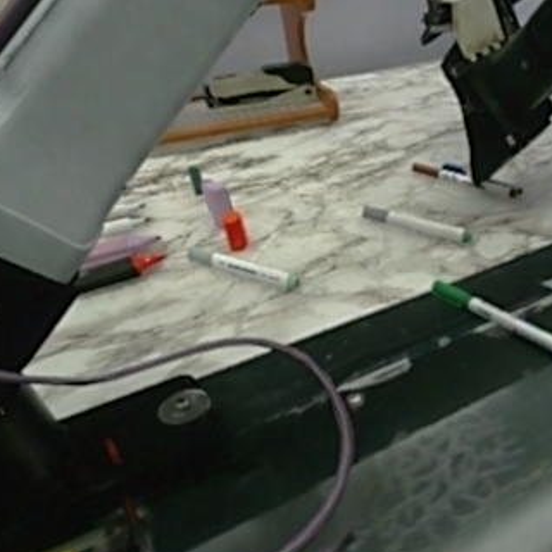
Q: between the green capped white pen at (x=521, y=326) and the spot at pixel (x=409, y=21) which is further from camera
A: The spot at pixel (x=409, y=21) lies farther out.
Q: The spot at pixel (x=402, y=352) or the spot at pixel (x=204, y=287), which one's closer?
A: That's the spot at pixel (x=402, y=352).
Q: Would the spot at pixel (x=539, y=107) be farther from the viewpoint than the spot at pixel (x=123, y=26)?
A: Yes
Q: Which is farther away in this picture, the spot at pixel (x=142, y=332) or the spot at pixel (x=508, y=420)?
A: The spot at pixel (x=142, y=332).
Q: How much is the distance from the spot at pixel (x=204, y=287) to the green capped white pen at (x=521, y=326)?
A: I get 27.5 cm.
